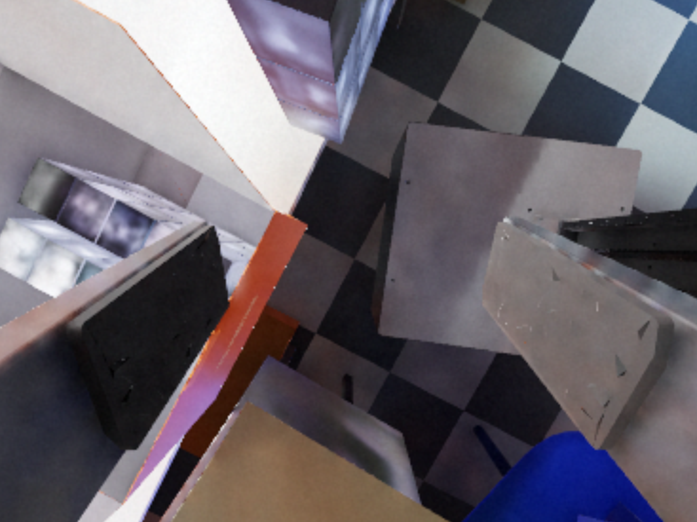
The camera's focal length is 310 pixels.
Operator: I'm trying to figure out if the pack seen at [50, 186] or the spot at [462, 156] is closer to the camera. Which?
a. the pack seen at [50, 186]
b. the spot at [462, 156]
Robot: a.
Operator: How far back from the lens is the spot at [675, 253]?
a. 86 in
b. 40 in
c. 9 in
d. 19 in
Robot: d.
Operator: is the spot at [75, 19] nearer to camera compared to the spot at [238, 486]
a. Yes
b. No
Robot: a.
Operator: Need the closer of the spot at [21, 12] and the spot at [245, 464] to the camera.
a. the spot at [21, 12]
b. the spot at [245, 464]
Robot: a.
Operator: Find the real distance, not the image one, between the pack seen at [50, 186] and the spot at [297, 519].
a. 14 in
b. 4 in
c. 26 in
d. 7 in
Robot: a.
